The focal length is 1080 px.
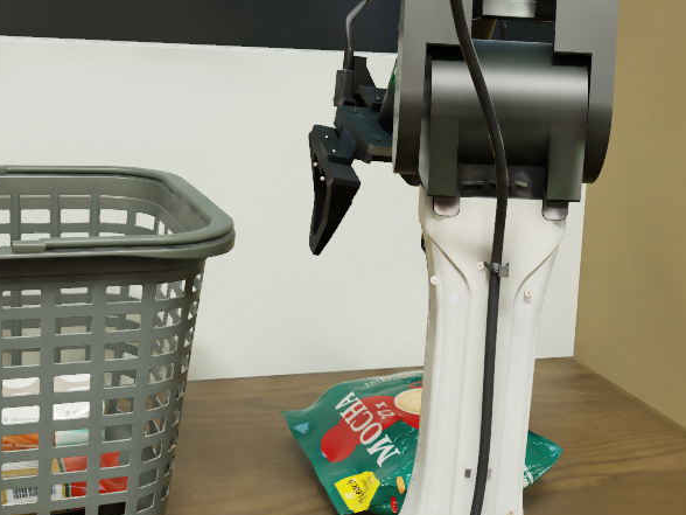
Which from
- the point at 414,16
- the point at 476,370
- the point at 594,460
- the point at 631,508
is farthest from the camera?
the point at 594,460

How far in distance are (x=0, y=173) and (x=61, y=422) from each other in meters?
0.31

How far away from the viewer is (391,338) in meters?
1.35

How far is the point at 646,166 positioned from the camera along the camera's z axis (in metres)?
1.26

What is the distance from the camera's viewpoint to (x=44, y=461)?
806mm

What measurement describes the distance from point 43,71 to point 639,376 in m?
0.77

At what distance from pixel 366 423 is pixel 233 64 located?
0.43 meters

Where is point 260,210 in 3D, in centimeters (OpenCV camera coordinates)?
(-9.5, -5.4, 125.1)

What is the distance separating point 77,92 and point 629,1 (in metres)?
0.64

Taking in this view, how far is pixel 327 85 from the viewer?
4.066ft

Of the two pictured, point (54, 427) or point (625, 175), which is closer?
point (54, 427)

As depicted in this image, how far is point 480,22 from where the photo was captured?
69.0 centimetres

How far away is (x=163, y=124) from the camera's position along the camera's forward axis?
118.8 centimetres

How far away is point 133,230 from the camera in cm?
102.8

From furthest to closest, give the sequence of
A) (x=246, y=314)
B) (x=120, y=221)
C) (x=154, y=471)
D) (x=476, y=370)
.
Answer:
(x=246, y=314)
(x=120, y=221)
(x=154, y=471)
(x=476, y=370)

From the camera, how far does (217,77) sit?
119.5cm

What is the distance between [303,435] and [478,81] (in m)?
0.70

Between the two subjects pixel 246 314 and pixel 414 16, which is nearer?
pixel 414 16

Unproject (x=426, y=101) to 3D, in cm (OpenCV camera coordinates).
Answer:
(3.8, -7.1, 48.7)

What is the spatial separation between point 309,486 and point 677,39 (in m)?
0.63

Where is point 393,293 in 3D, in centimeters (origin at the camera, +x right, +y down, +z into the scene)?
(6.3, 4.5, 133.6)

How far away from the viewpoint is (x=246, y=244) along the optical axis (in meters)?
1.26

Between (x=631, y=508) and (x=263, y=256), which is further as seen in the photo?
(x=263, y=256)
